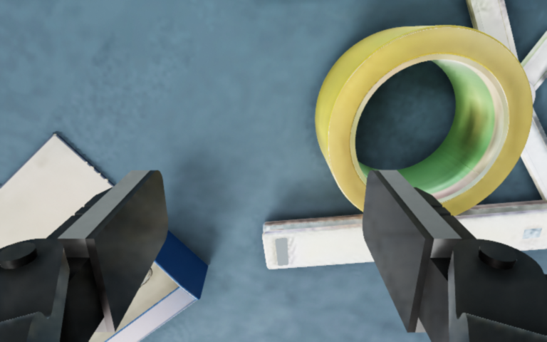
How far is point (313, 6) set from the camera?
19.6 centimetres

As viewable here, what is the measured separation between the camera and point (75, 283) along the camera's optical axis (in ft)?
0.19

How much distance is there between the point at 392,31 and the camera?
0.18 m

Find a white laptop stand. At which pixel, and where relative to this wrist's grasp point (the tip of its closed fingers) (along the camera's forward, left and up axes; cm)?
[285, 244], offset (14.0, -1.1, -4.1)

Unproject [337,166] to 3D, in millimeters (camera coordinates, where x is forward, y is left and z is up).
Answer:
(183, -35, 2)

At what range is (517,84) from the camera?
0.552 ft

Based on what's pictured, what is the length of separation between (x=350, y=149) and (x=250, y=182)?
0.273 feet

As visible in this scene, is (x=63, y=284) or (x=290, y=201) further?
(x=290, y=201)

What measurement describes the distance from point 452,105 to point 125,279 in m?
0.22

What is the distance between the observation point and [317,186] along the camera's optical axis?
0.24 meters

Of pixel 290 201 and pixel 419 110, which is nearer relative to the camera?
pixel 419 110

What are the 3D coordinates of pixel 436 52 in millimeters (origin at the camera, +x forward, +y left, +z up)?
(162, -78, 56)

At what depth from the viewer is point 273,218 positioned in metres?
0.25

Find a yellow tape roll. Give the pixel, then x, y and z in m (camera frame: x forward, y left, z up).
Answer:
(347, 87), at (0.167, -0.036, 0.041)

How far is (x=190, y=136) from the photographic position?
0.735 ft

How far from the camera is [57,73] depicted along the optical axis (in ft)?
0.68

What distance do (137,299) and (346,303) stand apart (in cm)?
16.9

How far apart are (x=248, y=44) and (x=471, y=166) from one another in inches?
5.81

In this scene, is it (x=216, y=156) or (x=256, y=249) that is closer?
(x=216, y=156)
